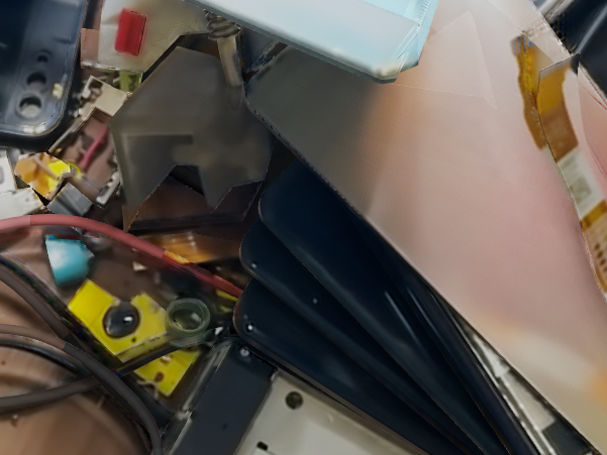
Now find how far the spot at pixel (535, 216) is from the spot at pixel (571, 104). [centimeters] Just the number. 3
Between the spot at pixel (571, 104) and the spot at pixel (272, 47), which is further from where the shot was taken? spot at pixel (272, 47)
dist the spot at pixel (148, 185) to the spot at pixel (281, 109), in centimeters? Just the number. 5
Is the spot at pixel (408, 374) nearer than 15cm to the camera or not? no
